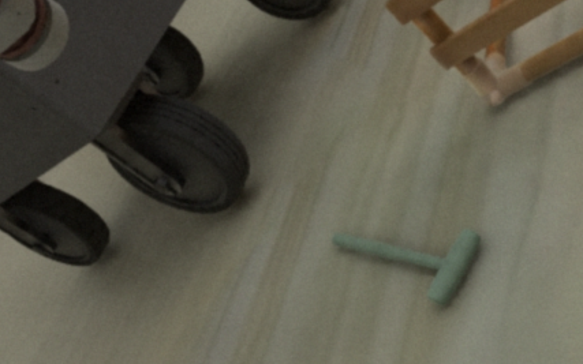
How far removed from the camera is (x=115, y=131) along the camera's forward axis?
0.788m

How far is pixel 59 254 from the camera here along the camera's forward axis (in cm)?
117.5

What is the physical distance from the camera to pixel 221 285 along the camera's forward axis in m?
0.769

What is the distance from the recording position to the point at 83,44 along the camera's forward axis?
708 millimetres

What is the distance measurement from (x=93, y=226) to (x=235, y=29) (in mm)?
537

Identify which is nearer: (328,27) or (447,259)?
(447,259)

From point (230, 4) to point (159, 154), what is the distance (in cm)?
86.8

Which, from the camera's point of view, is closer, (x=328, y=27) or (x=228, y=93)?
(x=328, y=27)

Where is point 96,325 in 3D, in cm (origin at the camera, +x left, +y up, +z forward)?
(26.0, -19.3, 98.7)

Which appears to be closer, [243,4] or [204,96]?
[204,96]

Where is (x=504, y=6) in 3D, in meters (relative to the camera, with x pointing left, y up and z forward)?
(-0.152, 0.126, 0.506)

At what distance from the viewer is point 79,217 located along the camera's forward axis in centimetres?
107.2

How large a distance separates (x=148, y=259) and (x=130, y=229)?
0.160 metres

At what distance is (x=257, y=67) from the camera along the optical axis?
116.6 centimetres

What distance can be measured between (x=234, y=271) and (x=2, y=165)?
0.273m

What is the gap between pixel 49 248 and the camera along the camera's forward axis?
1.104m

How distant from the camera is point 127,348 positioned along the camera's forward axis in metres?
0.856
